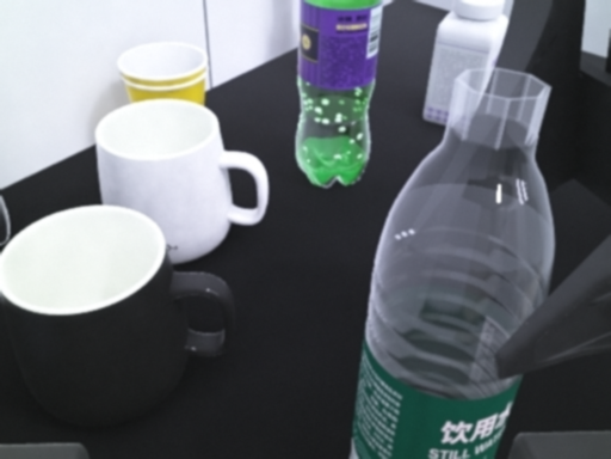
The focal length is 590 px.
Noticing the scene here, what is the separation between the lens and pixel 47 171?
52.2cm

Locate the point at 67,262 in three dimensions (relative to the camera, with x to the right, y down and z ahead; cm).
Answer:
(-14.0, 1.9, 34.6)

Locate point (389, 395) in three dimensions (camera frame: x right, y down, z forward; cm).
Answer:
(2.9, 5.8, 20.5)

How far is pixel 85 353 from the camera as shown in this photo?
11.08 inches

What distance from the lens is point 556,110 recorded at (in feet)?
0.703

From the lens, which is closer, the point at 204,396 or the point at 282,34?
the point at 204,396

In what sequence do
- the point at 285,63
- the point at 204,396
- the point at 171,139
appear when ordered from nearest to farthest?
the point at 204,396 → the point at 171,139 → the point at 285,63

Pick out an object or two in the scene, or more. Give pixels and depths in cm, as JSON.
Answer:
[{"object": "green soda bottle", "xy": [332, 43], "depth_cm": 42.5}, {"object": "black mug", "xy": [118, 314], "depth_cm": 27.9}, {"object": "white mug", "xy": [144, 166], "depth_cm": 37.2}, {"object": "clear water bottle", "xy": [432, 346], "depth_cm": 18.3}]

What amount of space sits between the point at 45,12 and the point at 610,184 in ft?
1.433

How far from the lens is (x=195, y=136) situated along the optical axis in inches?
17.63

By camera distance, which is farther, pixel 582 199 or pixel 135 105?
pixel 582 199

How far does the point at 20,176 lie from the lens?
51.3 cm

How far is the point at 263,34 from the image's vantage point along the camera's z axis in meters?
0.697

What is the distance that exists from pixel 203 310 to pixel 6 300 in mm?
142

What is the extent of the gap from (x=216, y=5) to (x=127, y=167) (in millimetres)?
313

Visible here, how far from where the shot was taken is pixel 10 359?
36.2cm

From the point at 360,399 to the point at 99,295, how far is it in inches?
8.37

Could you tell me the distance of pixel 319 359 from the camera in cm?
36.8
